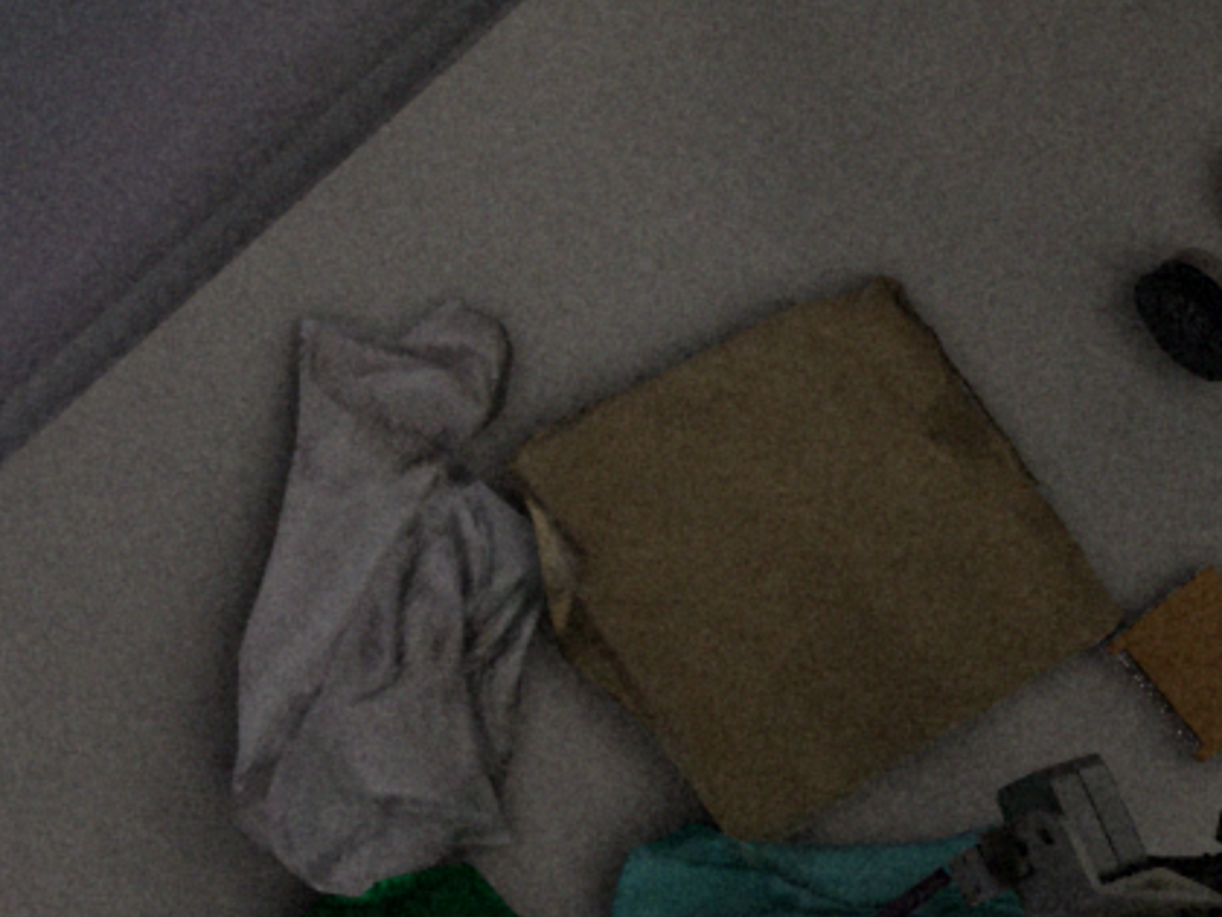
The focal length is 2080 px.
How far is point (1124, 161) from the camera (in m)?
1.09
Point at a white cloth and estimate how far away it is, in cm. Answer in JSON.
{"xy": [359, 609], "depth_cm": 98.1}
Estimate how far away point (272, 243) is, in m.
1.08
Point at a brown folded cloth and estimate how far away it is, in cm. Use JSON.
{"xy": [763, 519], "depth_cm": 100.7}
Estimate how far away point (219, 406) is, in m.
1.05
